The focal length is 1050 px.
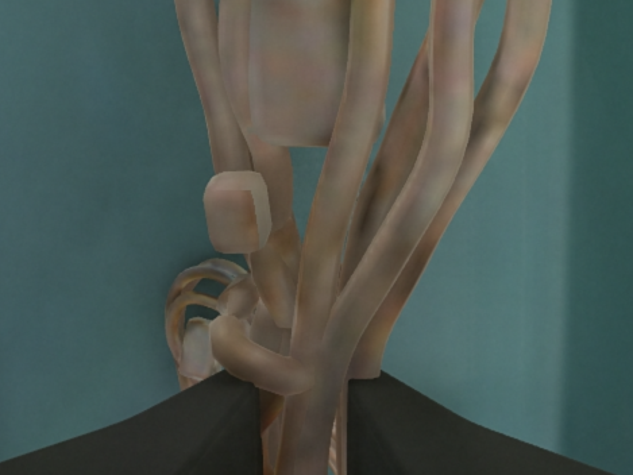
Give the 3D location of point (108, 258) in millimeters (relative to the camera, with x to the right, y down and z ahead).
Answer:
(-56, 6, 286)

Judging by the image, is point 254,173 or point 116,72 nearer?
point 254,173

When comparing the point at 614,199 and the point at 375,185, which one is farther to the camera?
the point at 614,199

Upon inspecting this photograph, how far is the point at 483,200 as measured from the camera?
294 mm

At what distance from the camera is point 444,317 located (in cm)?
30.1

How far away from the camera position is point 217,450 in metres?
0.069

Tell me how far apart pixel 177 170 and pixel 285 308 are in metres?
0.196

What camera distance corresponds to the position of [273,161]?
3.55 inches

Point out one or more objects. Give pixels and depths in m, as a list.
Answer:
- orange-beige cable (304,70): 0.087 m

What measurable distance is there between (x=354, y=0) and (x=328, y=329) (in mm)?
28

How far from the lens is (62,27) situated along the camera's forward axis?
27.1 cm

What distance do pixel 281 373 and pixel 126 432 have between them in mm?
24

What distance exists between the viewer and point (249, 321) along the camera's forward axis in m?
0.285

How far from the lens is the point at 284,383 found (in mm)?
90

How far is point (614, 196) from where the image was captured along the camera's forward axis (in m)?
0.264

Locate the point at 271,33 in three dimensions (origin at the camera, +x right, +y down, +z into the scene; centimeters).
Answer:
(-0.4, -1.7, 8.6)

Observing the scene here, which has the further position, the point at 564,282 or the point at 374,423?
the point at 564,282

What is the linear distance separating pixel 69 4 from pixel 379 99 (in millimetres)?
205
